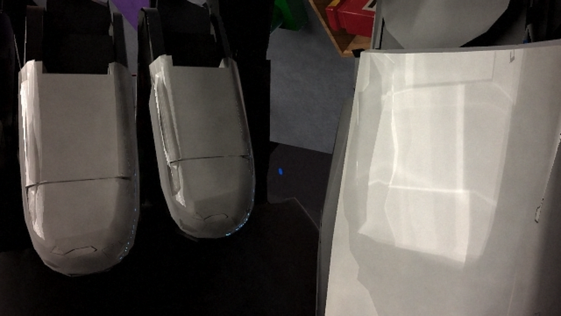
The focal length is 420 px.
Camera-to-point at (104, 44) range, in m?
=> 0.076 m.
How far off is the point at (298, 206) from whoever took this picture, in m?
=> 0.119 m.
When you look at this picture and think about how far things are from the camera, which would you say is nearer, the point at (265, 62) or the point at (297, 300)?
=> The point at (297, 300).
